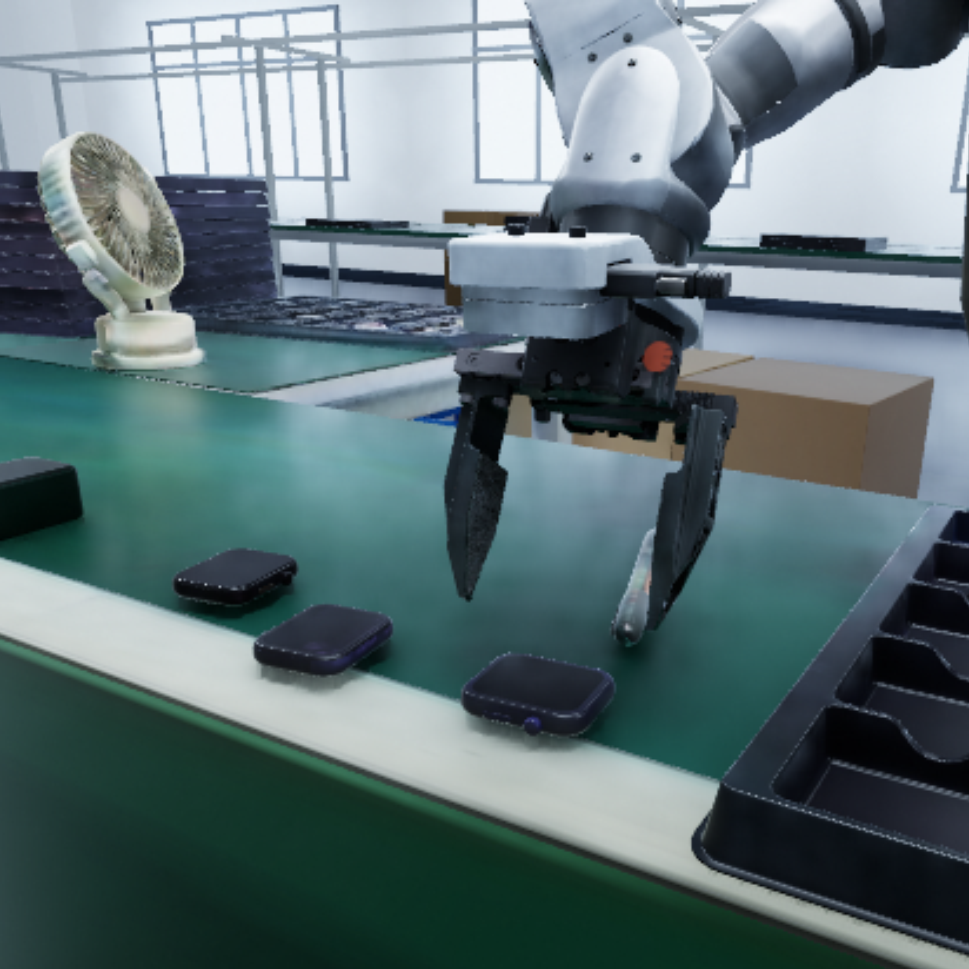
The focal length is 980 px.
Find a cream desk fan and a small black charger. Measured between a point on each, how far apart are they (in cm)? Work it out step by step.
Cream desk fan: at (92, 184), depth ≈ 91.3 cm
Small black charger: at (41, 488), depth ≈ 50.0 cm
Offset across the image ≈ 36.3 cm
Depth offset = 91.3 - 50.0 = 41.3 cm
Straight-line distance = √(offset across the image² + depth offset²) = √(36.3² + 41.3²) = 55.0 cm
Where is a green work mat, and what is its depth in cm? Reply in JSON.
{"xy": [229, 361], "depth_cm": 100.9}
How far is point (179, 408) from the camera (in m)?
0.798
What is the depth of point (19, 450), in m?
0.659
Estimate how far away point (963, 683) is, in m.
0.346
